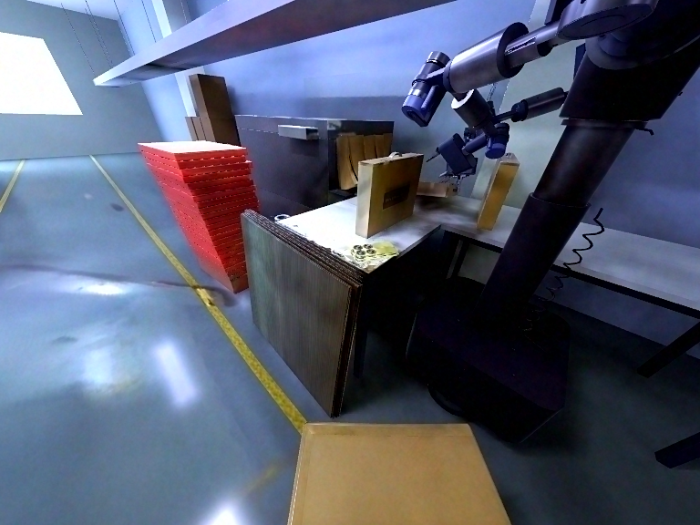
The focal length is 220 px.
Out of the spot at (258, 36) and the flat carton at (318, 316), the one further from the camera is the spot at (258, 36).
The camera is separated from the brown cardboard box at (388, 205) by 100 cm.
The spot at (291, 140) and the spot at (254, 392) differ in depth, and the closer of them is the spot at (254, 392).
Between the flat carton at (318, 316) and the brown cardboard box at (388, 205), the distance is 57 cm.
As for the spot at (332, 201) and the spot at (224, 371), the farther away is the spot at (332, 201).
